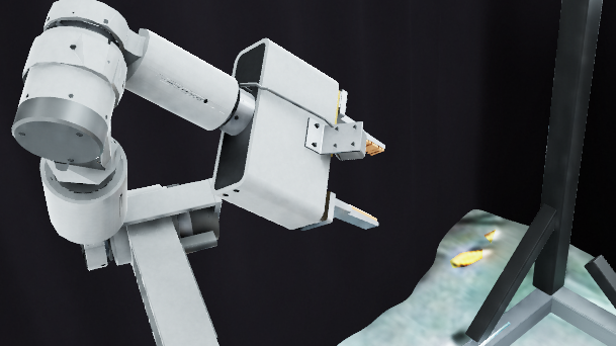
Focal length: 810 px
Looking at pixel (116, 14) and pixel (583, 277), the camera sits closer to pixel (116, 14).
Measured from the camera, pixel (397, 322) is 7.3 ft away.
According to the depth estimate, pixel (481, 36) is 7.3 ft from the camera.
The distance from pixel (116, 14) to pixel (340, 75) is 3.8 ft.
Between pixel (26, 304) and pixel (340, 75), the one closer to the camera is pixel (26, 304).
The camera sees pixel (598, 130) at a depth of 6.9 ft.
